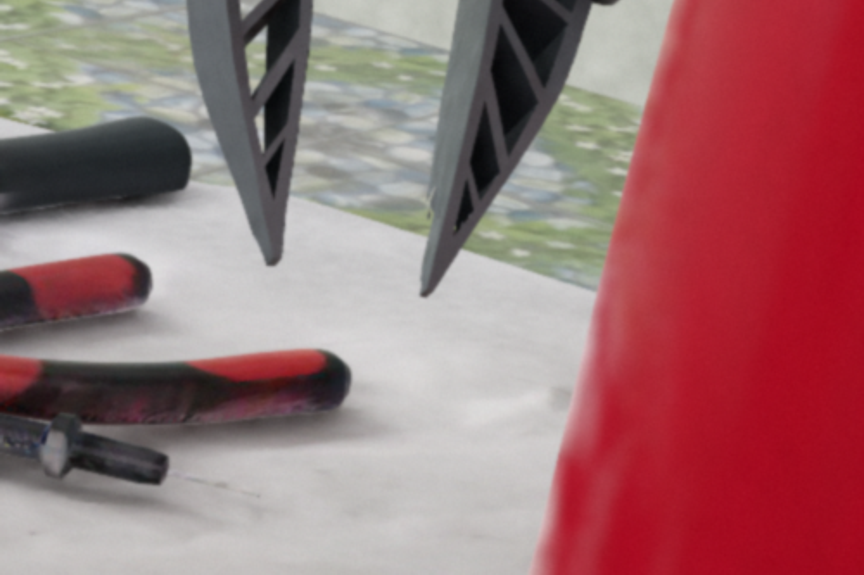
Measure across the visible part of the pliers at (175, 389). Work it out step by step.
Real size ≈ 1.4 cm
Edges: (175, 361), (176, 424)
Size in the image = sqrt((176 - 175)^2 + (424 - 361)^2) = 63 px
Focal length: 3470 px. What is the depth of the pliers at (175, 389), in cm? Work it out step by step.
Depth = focal length * real size / size in the image = 3470 * 1.4 / 63 = 77.1 cm
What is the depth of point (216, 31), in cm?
60.2
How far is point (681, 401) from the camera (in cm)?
44.8
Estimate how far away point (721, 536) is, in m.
0.440
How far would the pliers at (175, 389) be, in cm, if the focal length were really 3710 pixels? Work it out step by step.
Depth = focal length * real size / size in the image = 3710 * 1.4 / 63 = 82.4 cm
